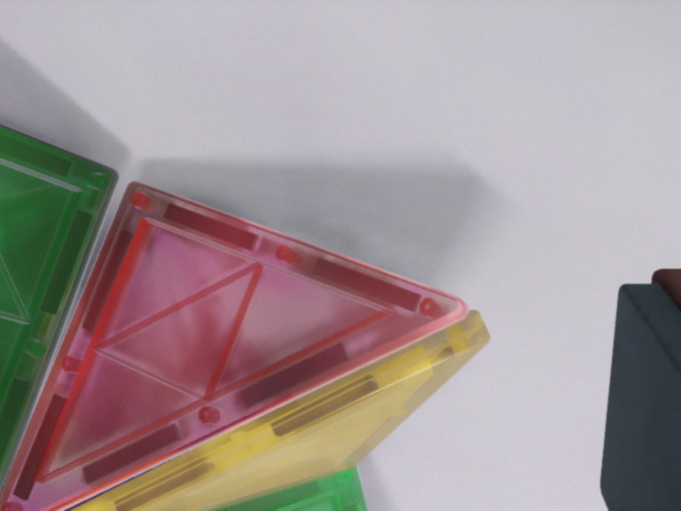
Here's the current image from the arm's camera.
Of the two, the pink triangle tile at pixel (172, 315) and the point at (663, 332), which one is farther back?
the pink triangle tile at pixel (172, 315)

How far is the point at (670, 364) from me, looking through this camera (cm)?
7.0 cm

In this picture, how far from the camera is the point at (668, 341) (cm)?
7.3 cm

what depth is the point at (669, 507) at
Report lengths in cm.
7.1 cm

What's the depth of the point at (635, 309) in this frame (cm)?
7.9 cm

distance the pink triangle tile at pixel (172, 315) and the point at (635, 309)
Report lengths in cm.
12.6 cm

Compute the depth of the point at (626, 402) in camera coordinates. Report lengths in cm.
8.1 cm

